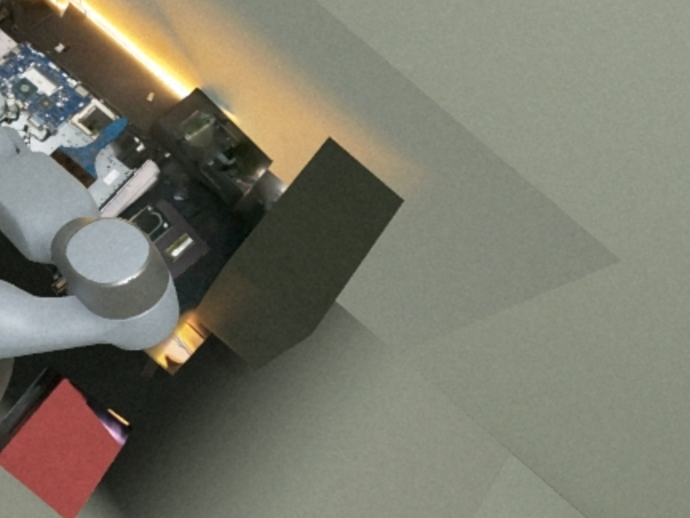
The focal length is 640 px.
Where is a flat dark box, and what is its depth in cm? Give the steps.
Location: (197, 139)
Opposite edges: (173, 107), (253, 187)
Span in the image = sqrt((253 - 173)^2 + (187 - 107)^2) = 113 px
True span: about 24.6 cm
Distance = focal length * true span / span in the image = 640 * 24.6 / 113 = 139.3 cm
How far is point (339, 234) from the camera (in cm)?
105.1
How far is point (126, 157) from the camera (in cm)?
135.9
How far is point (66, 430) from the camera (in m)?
1.386
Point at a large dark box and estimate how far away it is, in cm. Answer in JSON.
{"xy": [272, 309], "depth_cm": 100.9}
